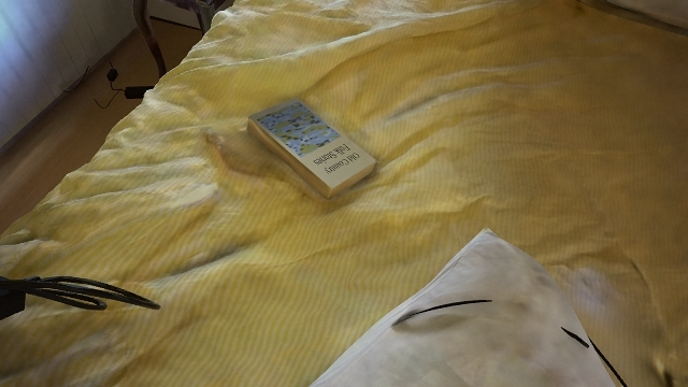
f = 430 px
(1) Is the spot at pixel (27, 242) nearer to the camera than the paperback book at pixel (320, 156), or the other way round?
Solution: the spot at pixel (27, 242)
(2) Give me the range from the camera to the spot at pixel (172, 306). Give it in centimetres.
Solution: 53.5 centimeters
(3) Of the spot at pixel (184, 161) and the spot at pixel (328, 377), which lies nearer to the camera?
Solution: the spot at pixel (328, 377)
(4) Which one's further back, the spot at pixel (138, 186) or the spot at pixel (682, 206)?
Solution: the spot at pixel (682, 206)
(5) Where along the depth axis is the spot at pixel (598, 40), counting from the camera (centimetres)?
Solution: 103.5 centimeters
(6) How far is the spot at pixel (27, 242) from the paperback book at pixel (320, 156) (centimetres)?
Solution: 41.7 centimeters
